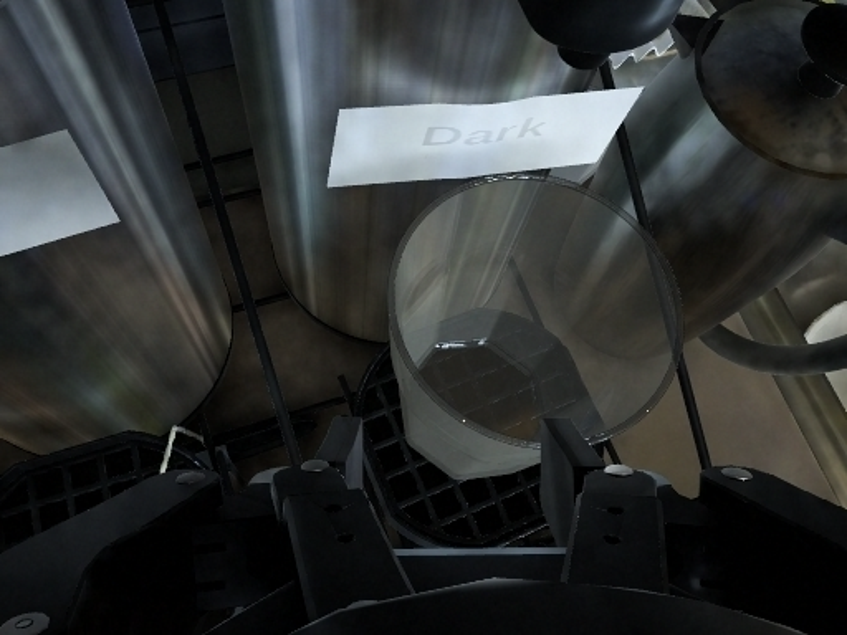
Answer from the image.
Question: For alignment with the drip tray grid at 134,453, is a left correction of the hand required? (Y/N)
Answer: Y.

Question: Horizontal alignment with the clear plastic container at 568,306 requires moving which way, left or right? Answer in a sentence.
Answer: Compared with the jaws, the clear plastic container at 568,306 is off to the right.

Question: Which is nearer the gripper, the drip tray at 114,440 or the black rack at 287,430? Answer in a sentence.
Answer: Of the black rack at 287,430 and the drip tray at 114,440, the fingers are closer to the black rack.

Question: Which side would I find pixel 73,477 on relative to my fingers, left or right? Tell me briefly.
Answer: Relative to the gripper, pixel 73,477 is on the left.

Question: How far vertically does the clear plastic container at 568,306 sit from the gripper's forward line, in the gripper's own frame? [cm] Answer in a sentence.
Answer: To bring the jaws onto the clear plastic container at 568,306 vertically in the wrist view, the gripper should travel 2.1 centimeters up.

Question: Would the gripper still be short of the drip tray grid at 134,453 after advancing 5 centimeters in the direction it points? (Y/N)
Answer: Y.

Question: How far is pixel 780,328 from my fingertips? [cm] Tell me briefly.
Answer: The distance from the fingertips to pixel 780,328 is 39.1 centimeters.

Question: teleop check: sideways distance from claw to pixel 28,521? [cm] Answer in a sentence.
Answer: The off-center distance of pixel 28,521 from the gripper centerline is 17.2 centimeters left.

